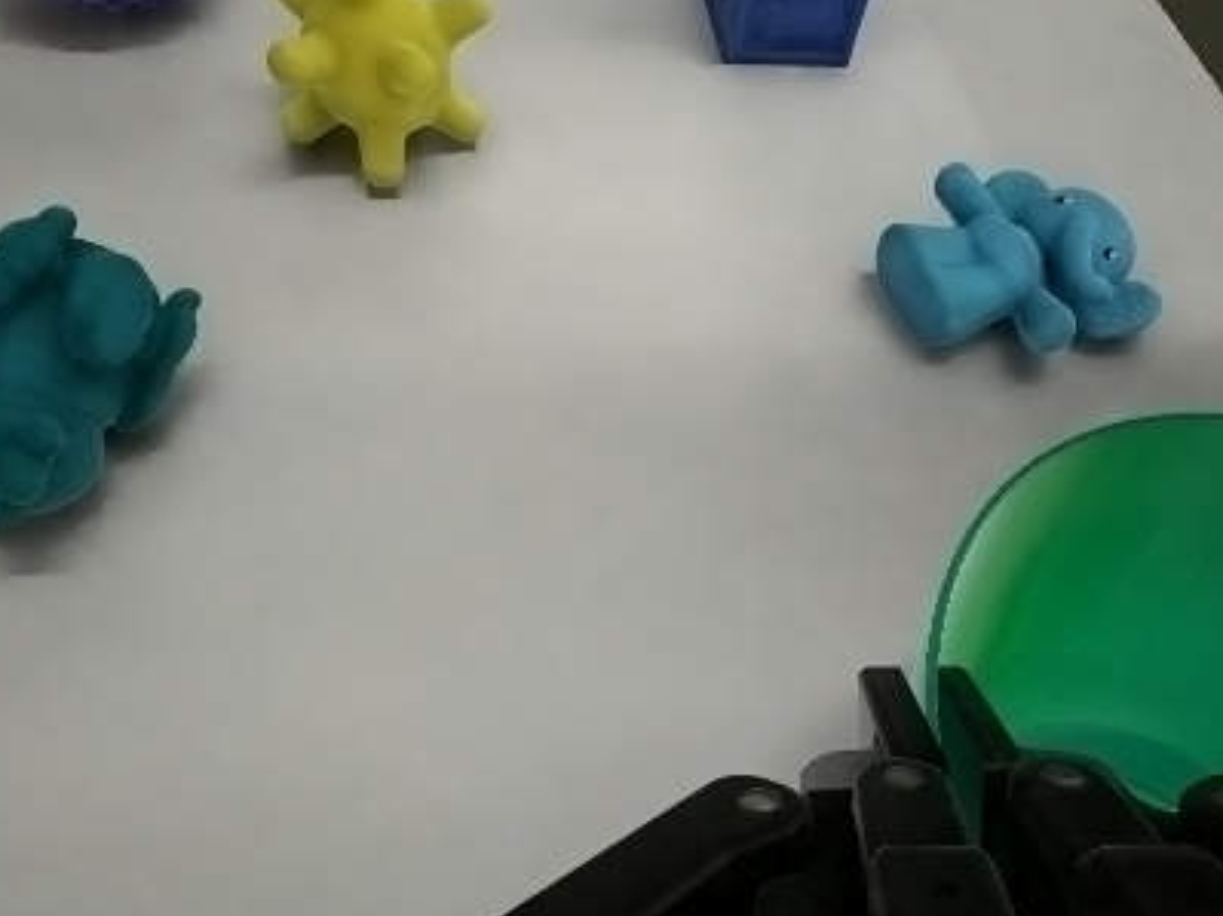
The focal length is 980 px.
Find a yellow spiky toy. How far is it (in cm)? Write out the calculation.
Pixel: (378, 62)
Edges: (267, 56), (450, 62)
Apparent span = √((450 - 267)² + (62 - 56)²) = 183 px
True span ≈ 5.6 cm
Depth = focal length · true span / apparent span = 980 · 5.6 / 183 = 30.0 cm
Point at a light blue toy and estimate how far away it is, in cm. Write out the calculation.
Pixel: (1089, 246)
Edges: (877, 250), (1134, 264)
Apparent span = √((1134 - 877)² + (264 - 250)²) = 257 px
True span ≈ 8.5 cm
Depth = focal length · true span / apparent span = 980 · 8.5 / 257 = 32.4 cm
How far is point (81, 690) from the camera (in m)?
0.231
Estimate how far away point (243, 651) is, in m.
0.242
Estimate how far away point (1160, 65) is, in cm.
43.6
